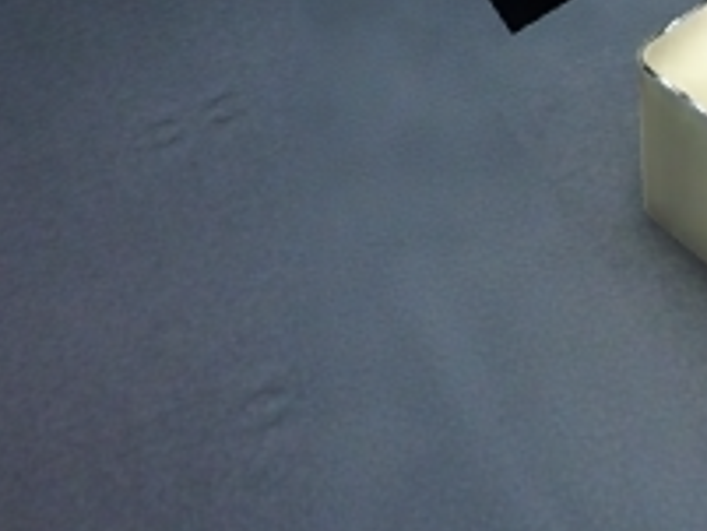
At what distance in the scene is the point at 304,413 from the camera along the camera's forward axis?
35.6 cm

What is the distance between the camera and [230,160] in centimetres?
42.3

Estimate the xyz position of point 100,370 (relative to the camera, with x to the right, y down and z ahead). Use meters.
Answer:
(-0.081, 0.033, 0.380)

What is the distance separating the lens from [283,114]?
432 millimetres

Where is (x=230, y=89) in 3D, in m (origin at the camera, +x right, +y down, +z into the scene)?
(-0.047, -0.067, 0.445)

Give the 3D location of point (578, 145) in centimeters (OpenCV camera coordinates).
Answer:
(7.6, -4.1, 39.4)

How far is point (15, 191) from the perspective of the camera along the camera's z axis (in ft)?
1.430

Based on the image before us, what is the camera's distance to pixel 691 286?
35.4 centimetres

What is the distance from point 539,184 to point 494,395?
80 millimetres

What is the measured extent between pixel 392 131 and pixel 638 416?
13.9 centimetres

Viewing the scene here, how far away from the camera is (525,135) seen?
15.82 inches

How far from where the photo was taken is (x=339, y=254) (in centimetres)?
38.8

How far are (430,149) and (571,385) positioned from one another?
10.5cm

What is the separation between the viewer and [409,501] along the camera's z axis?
33.2 cm

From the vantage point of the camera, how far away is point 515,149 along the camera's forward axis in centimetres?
39.9
